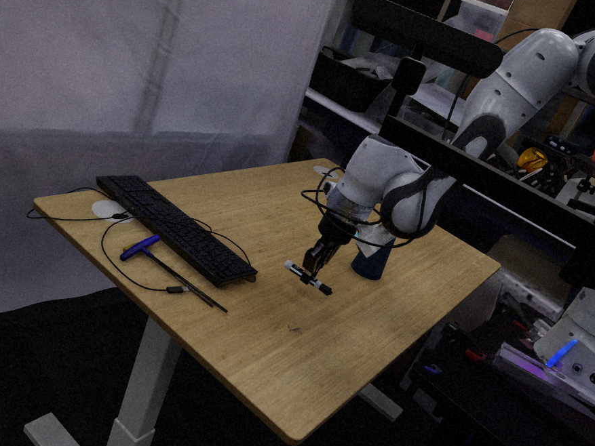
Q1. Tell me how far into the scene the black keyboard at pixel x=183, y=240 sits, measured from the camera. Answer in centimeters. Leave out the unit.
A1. 118.7

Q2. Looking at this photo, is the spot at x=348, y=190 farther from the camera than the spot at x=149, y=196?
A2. no

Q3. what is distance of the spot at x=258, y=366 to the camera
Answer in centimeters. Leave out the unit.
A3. 96.3

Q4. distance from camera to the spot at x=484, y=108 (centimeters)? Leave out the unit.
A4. 92.7

